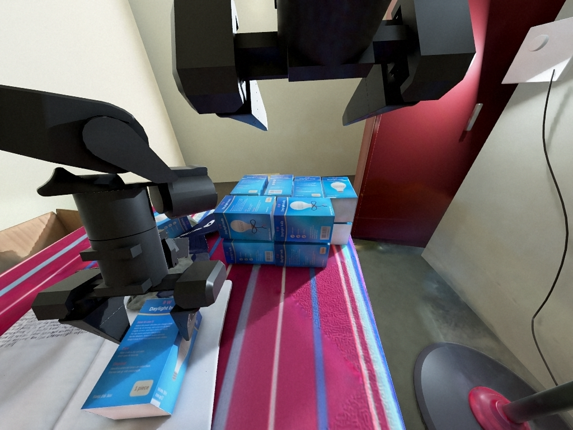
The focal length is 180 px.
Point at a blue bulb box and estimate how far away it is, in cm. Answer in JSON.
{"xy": [145, 369], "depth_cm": 19.6}
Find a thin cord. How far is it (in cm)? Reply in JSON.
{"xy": [535, 314], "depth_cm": 74.6}
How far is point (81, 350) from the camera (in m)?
0.268
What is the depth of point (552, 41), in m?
0.688
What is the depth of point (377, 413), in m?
0.214
